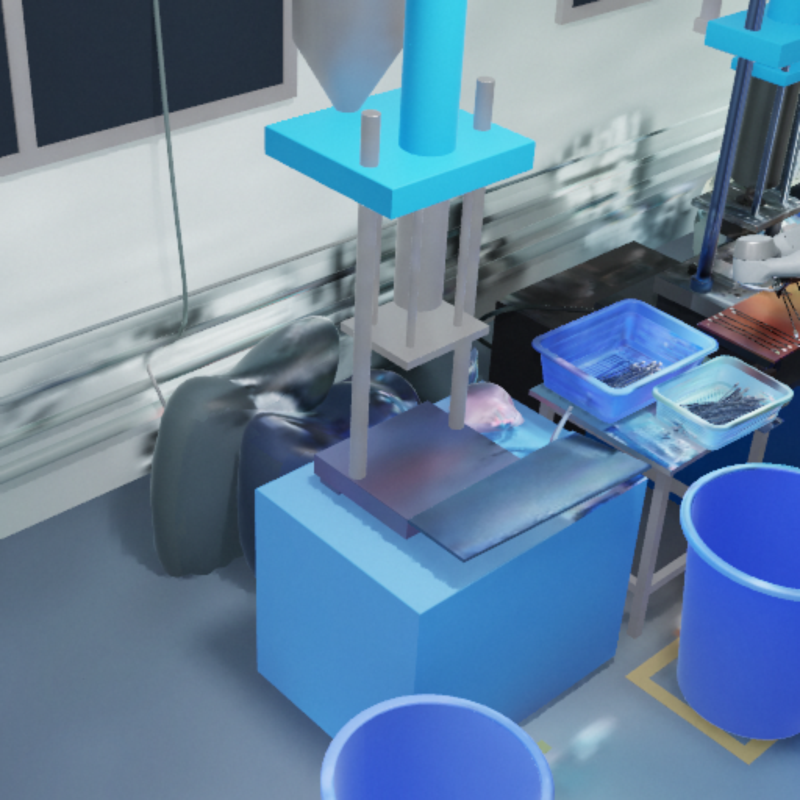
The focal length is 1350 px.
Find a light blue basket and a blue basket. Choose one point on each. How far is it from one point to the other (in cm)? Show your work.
Light blue basket: at (717, 375), depth ≈ 381.4 cm
Blue basket: at (608, 336), depth ≈ 393.2 cm
Offset in the image plane ≈ 31.3 cm
Depth offset = 393.2 - 381.4 = 11.8 cm
Total distance = √(offset in the image plane² + depth offset²) = √(31.3² + 11.8²) = 33.5 cm
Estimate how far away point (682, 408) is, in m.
3.562
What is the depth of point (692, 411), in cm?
367.7
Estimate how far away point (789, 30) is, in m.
3.646
